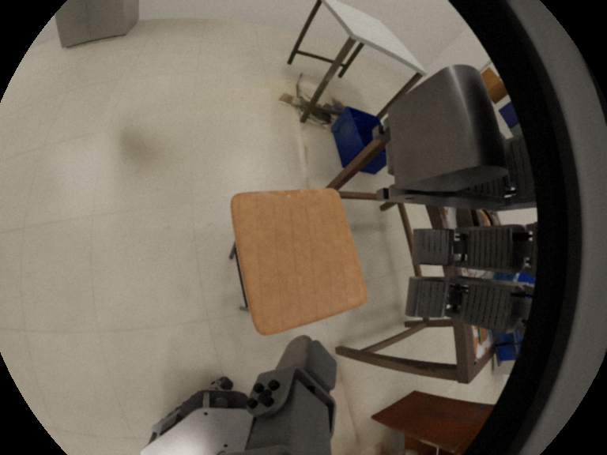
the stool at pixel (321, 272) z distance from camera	22 inches
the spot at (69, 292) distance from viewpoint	26 inches
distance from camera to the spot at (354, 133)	56 inches
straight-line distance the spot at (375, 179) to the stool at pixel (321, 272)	52 inches
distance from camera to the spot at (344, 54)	40 inches
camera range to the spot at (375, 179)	66 inches
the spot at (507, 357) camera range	18 inches
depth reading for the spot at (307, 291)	21 inches
